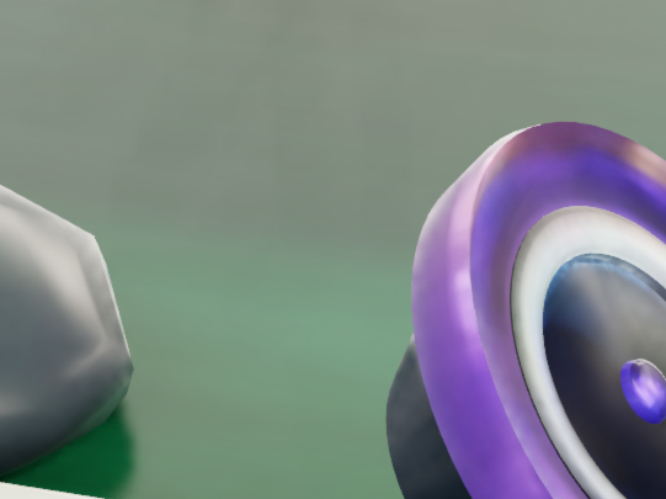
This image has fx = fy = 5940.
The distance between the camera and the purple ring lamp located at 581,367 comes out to 1.21 meters.
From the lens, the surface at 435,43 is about 1.65 meters away.
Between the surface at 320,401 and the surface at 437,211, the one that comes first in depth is the surface at 437,211.
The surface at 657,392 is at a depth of 1.22 meters.
